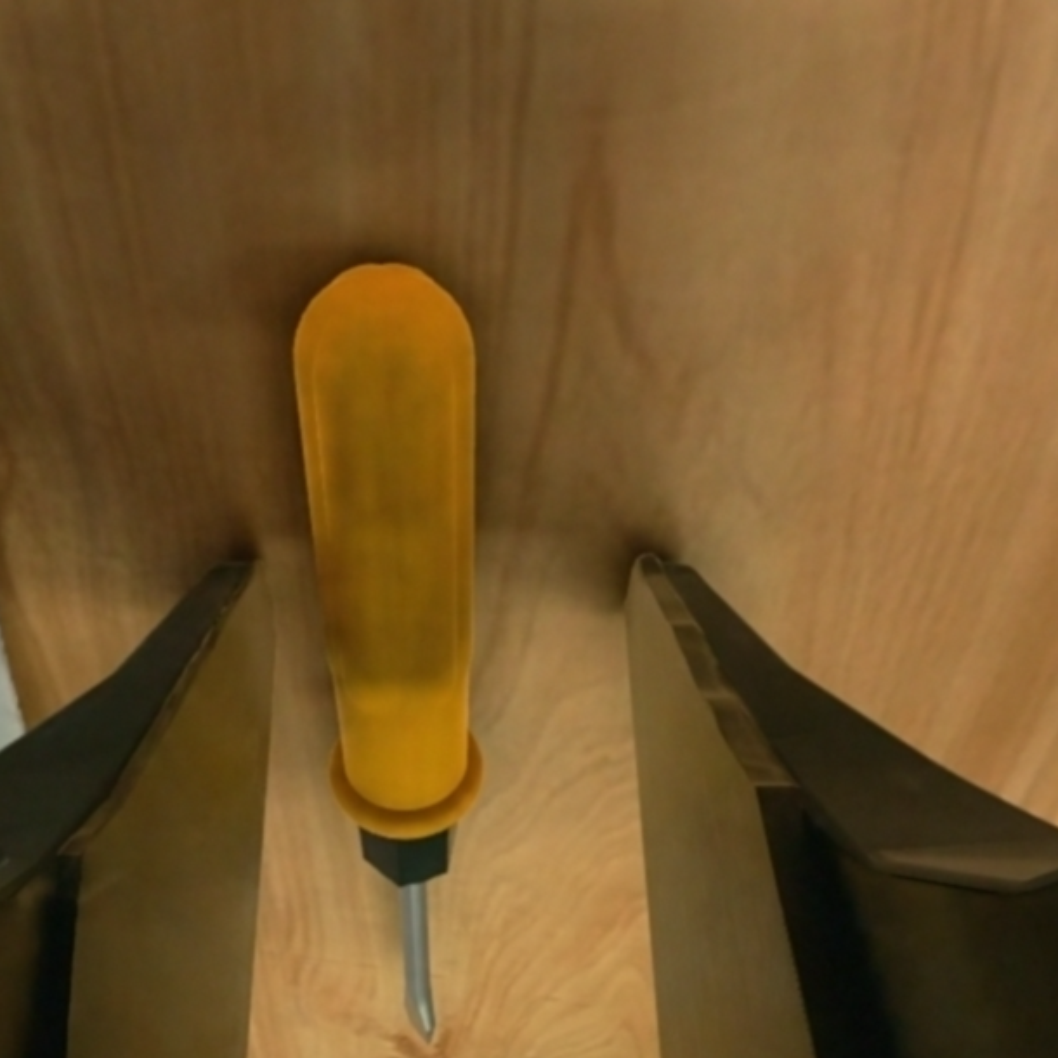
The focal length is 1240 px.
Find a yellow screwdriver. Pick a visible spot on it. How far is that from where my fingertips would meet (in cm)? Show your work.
Where the fingertips would meet: pixel (440, 559), depth ~ 14.2 cm
Yellow screwdriver: pixel (413, 611), depth ~ 12.8 cm
Forward = object depth - fingertip depth = 12.8 - 14.2 = -1.4 cm
Right of the fingertips ~ -0.3 cm
Down from the fingertips ~ 0.5 cm
Straight-line distance = sqrt(forward**2 + right**2 + down**2) = sqrt((-1.4)**2 + (-0.3)**2 + 0.5**2) = 1.5 cm
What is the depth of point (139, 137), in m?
0.110
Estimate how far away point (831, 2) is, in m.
0.102
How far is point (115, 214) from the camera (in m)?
0.115
